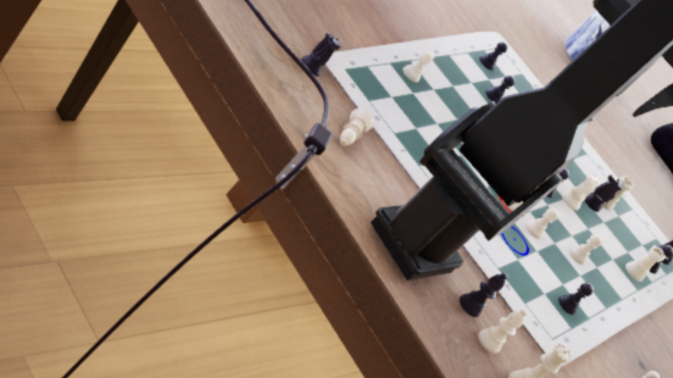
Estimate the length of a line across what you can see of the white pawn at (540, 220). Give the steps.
Actual size: about 3.3 cm
Edges: (530, 234), (552, 207)
Apparent size = sqrt((552 - 530)^2 + (234 - 207)^2) = 35 px
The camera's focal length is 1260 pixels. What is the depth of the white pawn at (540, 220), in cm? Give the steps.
Distance = focal length * actual size / apparent size = 1260 * 3.3 / 35 = 118.8 cm
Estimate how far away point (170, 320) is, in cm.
192.3
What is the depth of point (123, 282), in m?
1.91
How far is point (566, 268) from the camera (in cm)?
117.3
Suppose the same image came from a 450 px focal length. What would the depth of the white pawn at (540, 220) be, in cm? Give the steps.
Distance = focal length * actual size / apparent size = 450 * 3.3 / 35 = 42.4 cm
